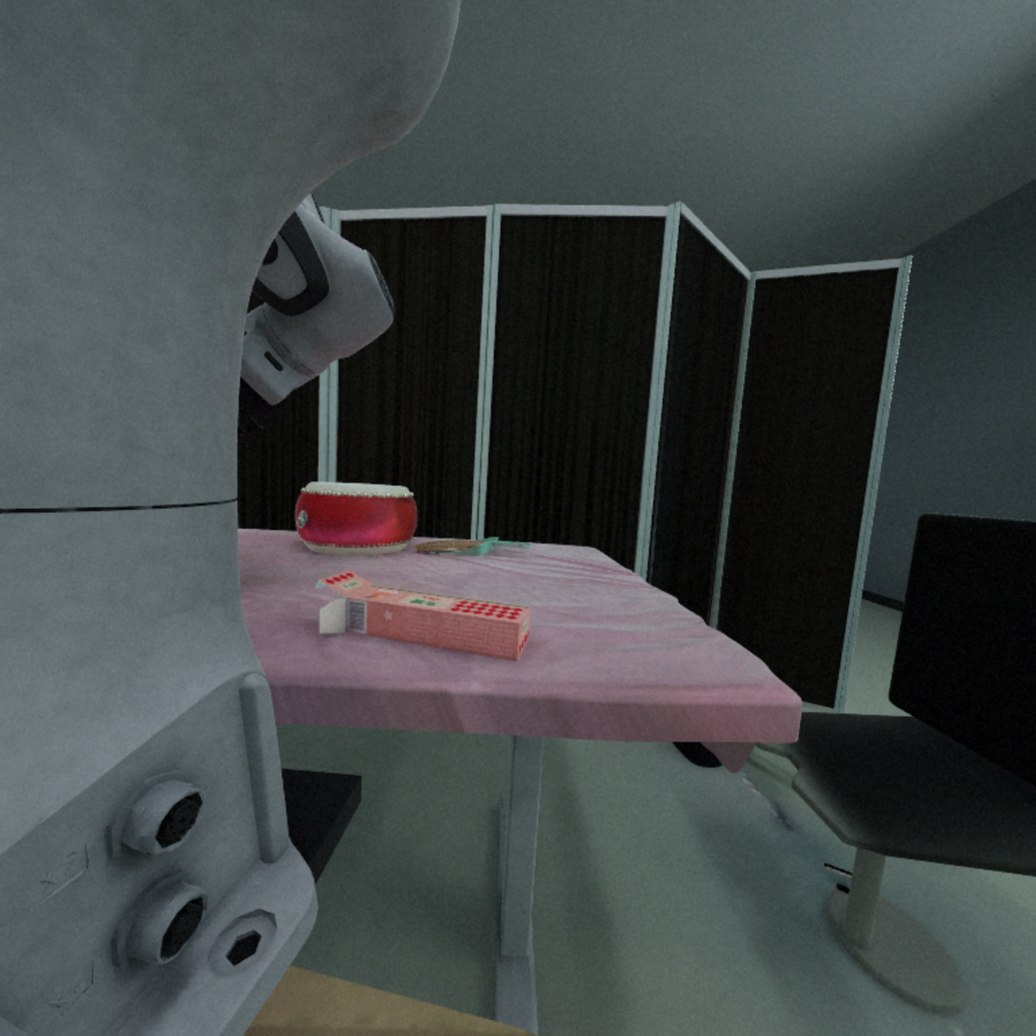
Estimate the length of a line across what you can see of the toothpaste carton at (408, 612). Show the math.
Physical span ≈ 19.4 cm
Edges: (330, 601), (528, 629)
Span in pixels = √((528 − 330)² + (629 − 601)²) = 200 px
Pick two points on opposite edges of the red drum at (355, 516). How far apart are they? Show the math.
Physical span ≈ 13.8 cm
Edges: (354, 555), (357, 483)
Span in pixels = √((357 − 354)² + (555 − 483)²) = 72 px
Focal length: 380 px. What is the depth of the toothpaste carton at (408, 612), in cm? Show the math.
Depth = focal length × physical span / span in pixels = 380 × 19.4 / 200 = 36.9 cm
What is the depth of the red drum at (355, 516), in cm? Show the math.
Depth = focal length × physical span / span in pixels = 380 × 13.8 / 72 = 72.8 cm
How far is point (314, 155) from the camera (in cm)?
13.2
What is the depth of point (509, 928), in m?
0.66
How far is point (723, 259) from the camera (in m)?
1.37
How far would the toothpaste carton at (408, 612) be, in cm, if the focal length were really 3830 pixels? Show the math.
Depth = focal length × physical span / span in pixels = 3830 × 19.4 / 200 = 371.5 cm
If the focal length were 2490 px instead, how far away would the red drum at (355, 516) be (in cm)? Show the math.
Depth = focal length × physical span / span in pixels = 2490 × 13.8 / 72 = 477.2 cm
